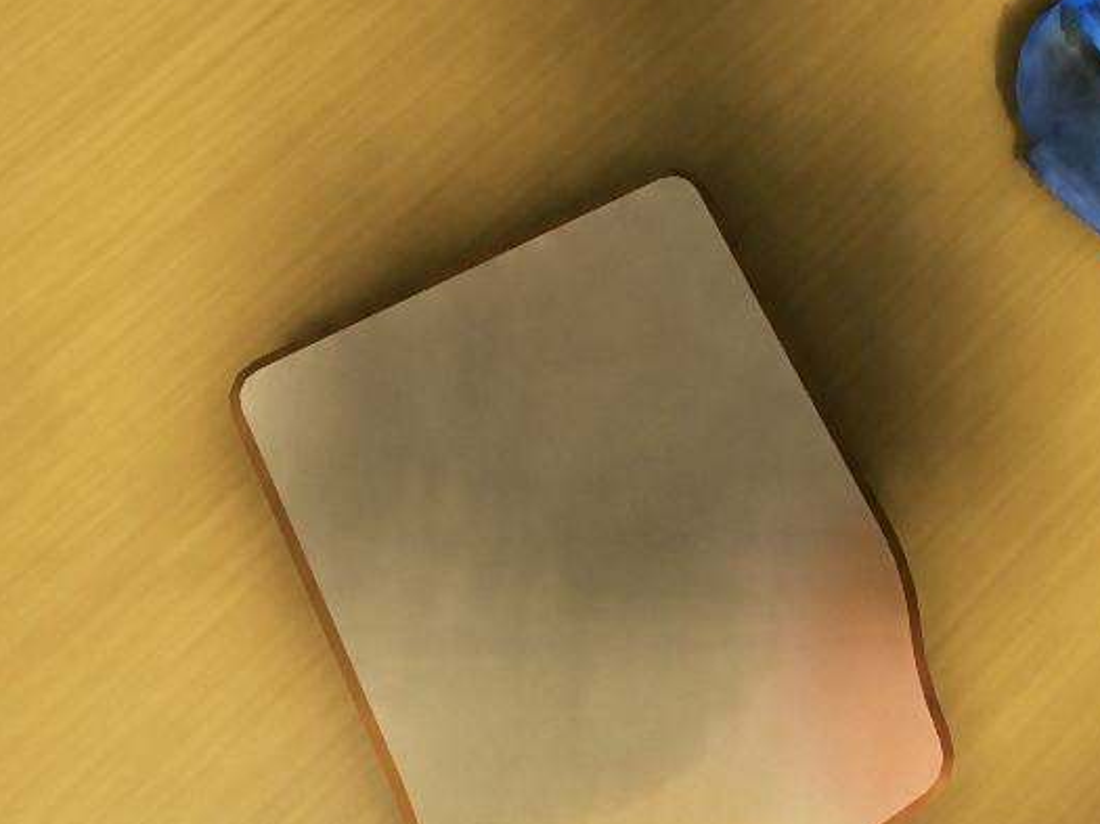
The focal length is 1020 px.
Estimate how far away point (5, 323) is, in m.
0.21
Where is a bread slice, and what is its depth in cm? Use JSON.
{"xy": [556, 451], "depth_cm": 18.2}
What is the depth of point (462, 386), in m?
0.18
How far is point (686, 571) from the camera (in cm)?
17.8
